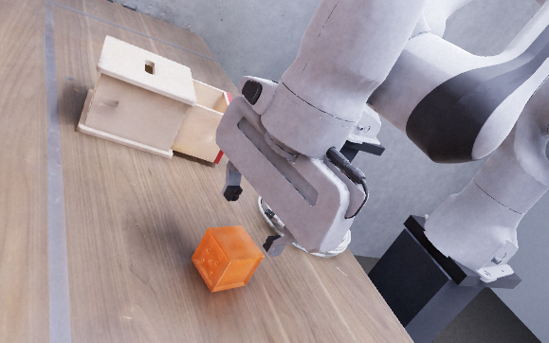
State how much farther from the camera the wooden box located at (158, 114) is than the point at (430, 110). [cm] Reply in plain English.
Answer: Approximately 26.5cm.
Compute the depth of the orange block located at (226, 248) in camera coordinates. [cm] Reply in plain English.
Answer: Close to 49.4cm.
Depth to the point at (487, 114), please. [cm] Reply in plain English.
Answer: Somewhere near 37.7cm.
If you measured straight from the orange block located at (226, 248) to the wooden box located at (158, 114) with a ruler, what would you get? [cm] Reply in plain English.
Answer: I get 27.0cm.
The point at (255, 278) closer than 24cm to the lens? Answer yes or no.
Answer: No
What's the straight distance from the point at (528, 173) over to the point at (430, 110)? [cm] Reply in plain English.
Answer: Around 50.7cm, point to point.
